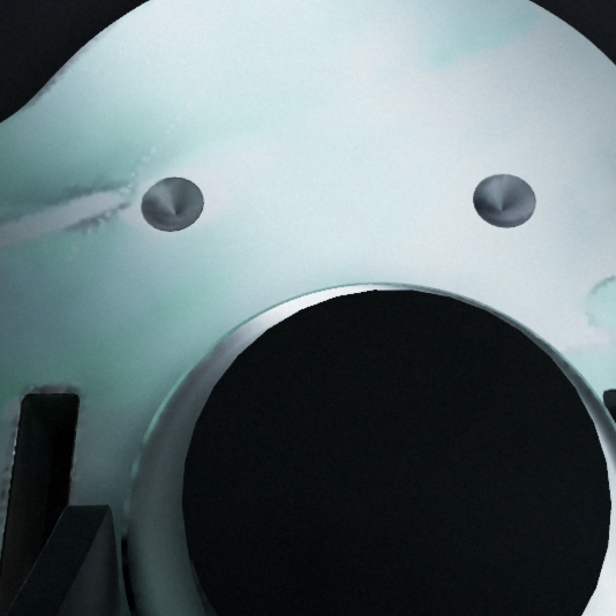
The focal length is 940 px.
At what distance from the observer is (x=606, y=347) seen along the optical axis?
0.182m

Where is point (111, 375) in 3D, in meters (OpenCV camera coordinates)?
(-0.038, 0.013, 0.183)

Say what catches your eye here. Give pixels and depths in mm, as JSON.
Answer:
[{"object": "black round disc", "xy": [389, 458], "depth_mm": 133}]

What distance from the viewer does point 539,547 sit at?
12.8cm

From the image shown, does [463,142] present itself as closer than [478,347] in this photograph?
No

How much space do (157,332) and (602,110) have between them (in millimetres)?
108

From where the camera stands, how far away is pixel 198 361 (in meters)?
0.163

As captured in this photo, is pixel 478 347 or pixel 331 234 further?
pixel 331 234

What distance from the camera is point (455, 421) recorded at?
13.6cm

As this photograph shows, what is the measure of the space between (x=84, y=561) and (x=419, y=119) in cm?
12.0

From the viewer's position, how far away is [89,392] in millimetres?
181

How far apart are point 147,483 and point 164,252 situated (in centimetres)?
5.7

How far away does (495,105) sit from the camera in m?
0.207

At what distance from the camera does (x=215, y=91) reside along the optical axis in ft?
0.690

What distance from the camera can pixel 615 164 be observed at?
20.0 cm

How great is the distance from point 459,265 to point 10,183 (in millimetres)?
96

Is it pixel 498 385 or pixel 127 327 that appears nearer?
pixel 498 385

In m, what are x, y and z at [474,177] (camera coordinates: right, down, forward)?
(0.036, -0.028, 0.199)
